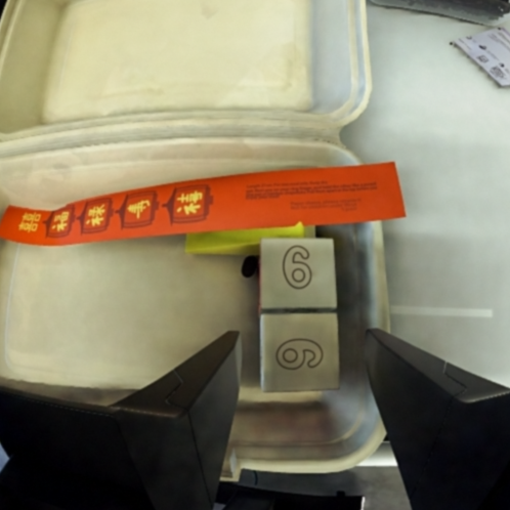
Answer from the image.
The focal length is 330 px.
How far is the fingertip position from the orange strip at pixel 351,202?
[A] 46 millimeters
[B] 31 millimeters
[C] 67 millimeters
-> C
how far is the hand from the small packet at pixel 509,66 at the finger tips
[A] 269 millimeters
[B] 1162 millimeters
[C] 2418 millimeters
[D] 559 millimeters
-> A
Distance between end-effector fingertips and the cube at pixel 284,356? Answer in millimeters.
-> 15 millimeters
